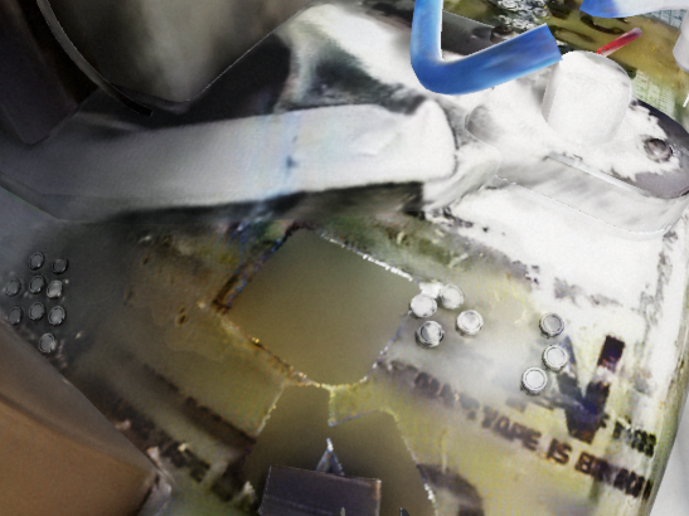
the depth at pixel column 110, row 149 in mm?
Around 229 millimetres
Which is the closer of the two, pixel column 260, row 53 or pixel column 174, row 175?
Pixel column 174, row 175
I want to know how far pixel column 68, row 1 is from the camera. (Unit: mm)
Around 205 millimetres
